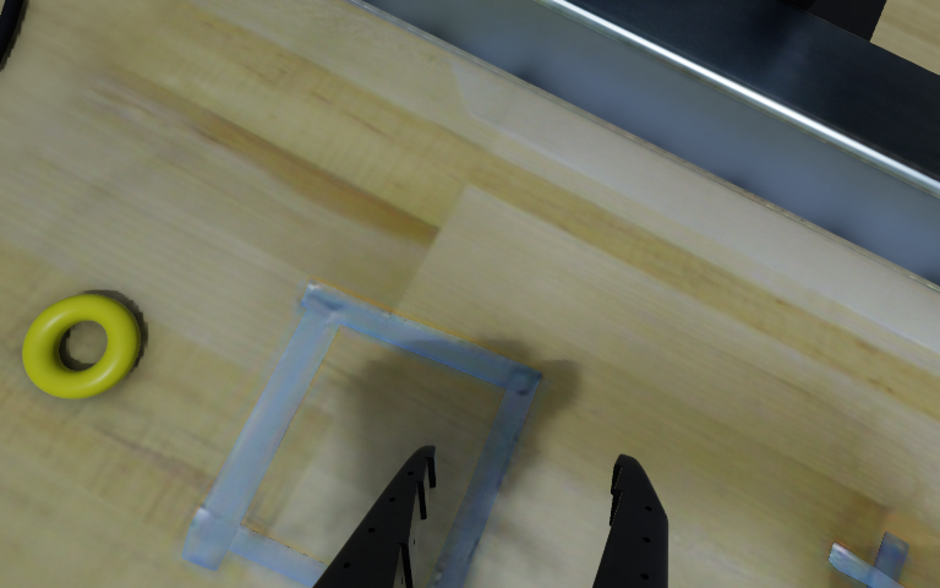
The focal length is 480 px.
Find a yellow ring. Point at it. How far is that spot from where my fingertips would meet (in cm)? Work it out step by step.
Where the fingertips would meet: at (481, 449), depth ≈ 14.8 cm
Yellow ring: at (119, 339), depth ≈ 18.1 cm
Forward = object depth − fingertip depth = 18.1 − 14.8 = 3.3 cm
Right of the fingertips ≈ -13.6 cm
Down from the fingertips ≈ -3.0 cm
Straight-line distance = √(forward² + right² + down²) = √(3.3² + (-13.6)² + (-3.0)²) = 14.3 cm
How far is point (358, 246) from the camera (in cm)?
20.7
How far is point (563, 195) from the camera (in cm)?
22.0
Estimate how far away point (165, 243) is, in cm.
20.1
